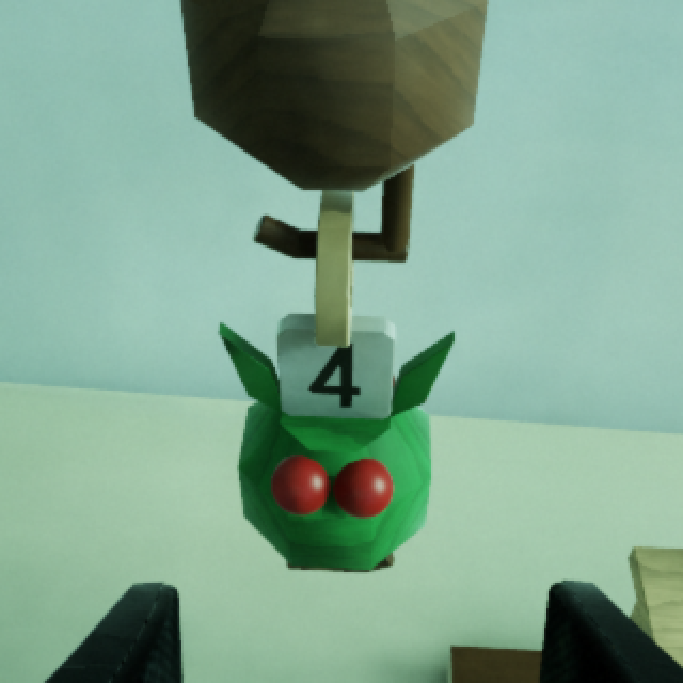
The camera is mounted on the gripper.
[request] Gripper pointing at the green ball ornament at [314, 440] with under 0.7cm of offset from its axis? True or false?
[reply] false
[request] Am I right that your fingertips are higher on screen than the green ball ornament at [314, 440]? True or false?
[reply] False.
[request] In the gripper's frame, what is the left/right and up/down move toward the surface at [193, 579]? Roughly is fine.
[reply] Shift 6cm left and 13cm down.
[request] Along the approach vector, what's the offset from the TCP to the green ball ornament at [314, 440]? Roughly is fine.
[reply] About 4cm, forward only.
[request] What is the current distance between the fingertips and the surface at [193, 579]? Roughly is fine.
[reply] The gap is 25cm.
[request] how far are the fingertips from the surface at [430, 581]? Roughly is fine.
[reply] About 24cm straight-line.
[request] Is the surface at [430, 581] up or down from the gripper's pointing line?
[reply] Move the gripper down.
